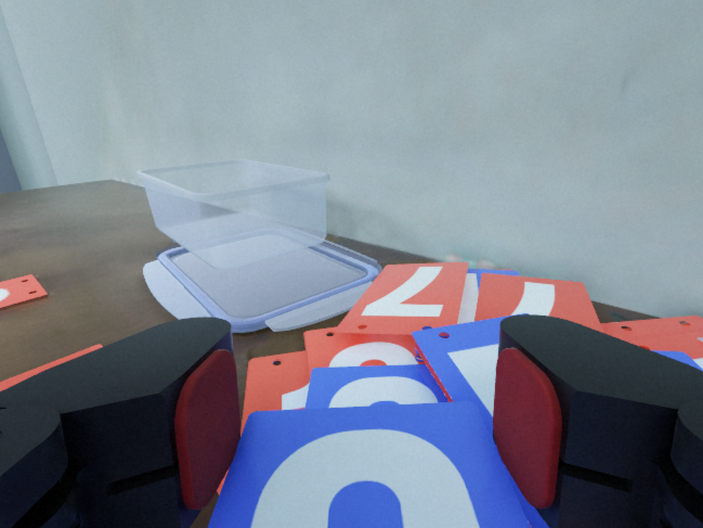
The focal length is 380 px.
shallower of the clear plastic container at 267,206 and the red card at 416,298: the red card
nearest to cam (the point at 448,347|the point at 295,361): the point at 448,347
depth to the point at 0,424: 0.069 meters
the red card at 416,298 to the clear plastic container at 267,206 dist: 0.180 meters
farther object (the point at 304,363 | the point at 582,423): the point at 304,363
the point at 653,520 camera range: 0.073 meters
